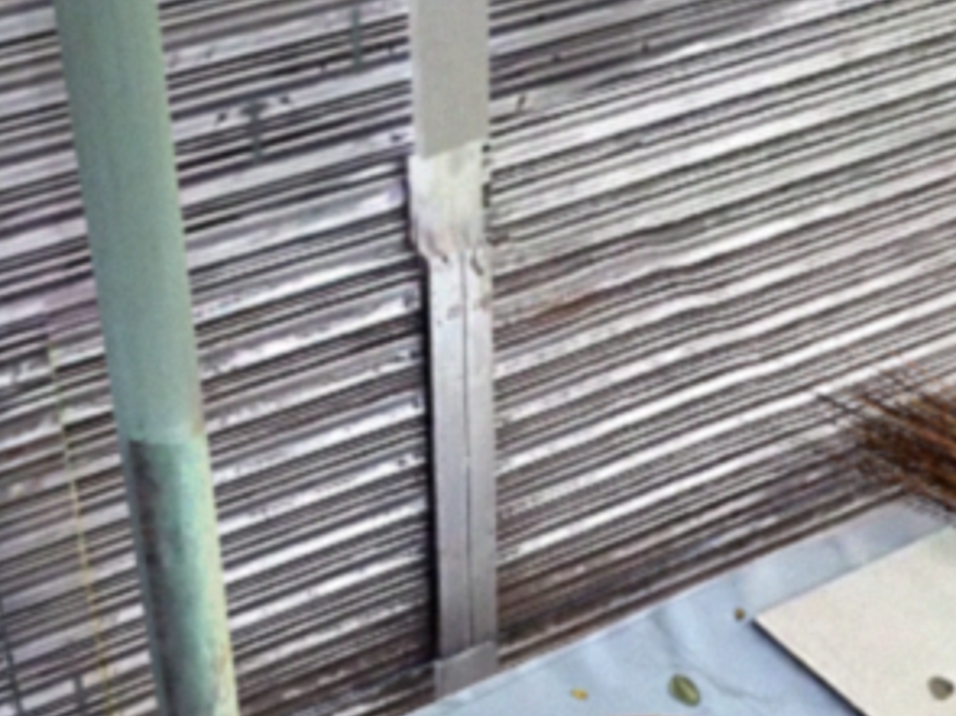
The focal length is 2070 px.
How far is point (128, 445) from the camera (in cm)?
205.9
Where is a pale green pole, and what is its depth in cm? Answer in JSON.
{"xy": [121, 59], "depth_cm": 179.0}
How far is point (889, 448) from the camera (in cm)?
272.1
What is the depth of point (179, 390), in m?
2.02
